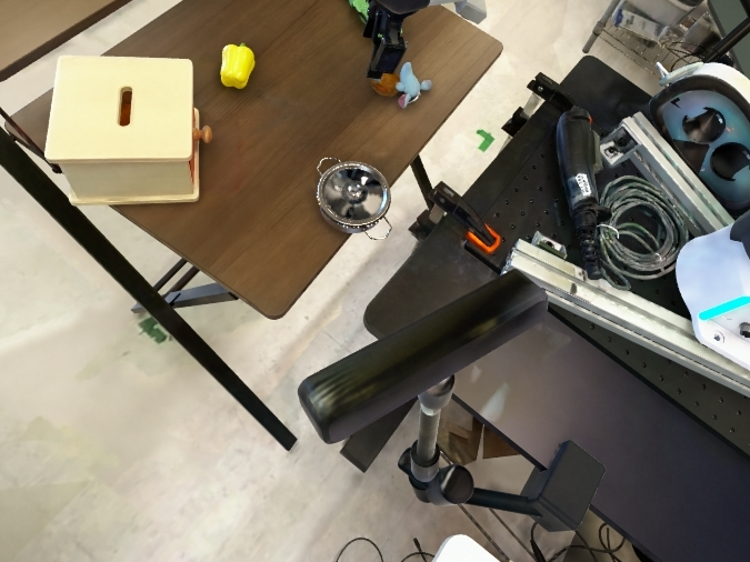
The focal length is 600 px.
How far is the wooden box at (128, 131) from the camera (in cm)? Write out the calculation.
Real size ≈ 18.3 cm
Edge pixels: (128, 56), (128, 204)
Size in the image = 204 - 56 = 148 px
Distance = focal length × real size / size in the image = 600 × 18.3 / 148 = 74.2 cm
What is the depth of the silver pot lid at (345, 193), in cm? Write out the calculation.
Real size ≈ 9.6 cm
Edge pixels: (318, 193), (389, 193)
Size in the image = 389 - 318 = 71 px
Distance = focal length × real size / size in the image = 600 × 9.6 / 71 = 81.1 cm
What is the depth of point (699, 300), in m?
0.70
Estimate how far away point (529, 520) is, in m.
1.33
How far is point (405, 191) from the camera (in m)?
1.70
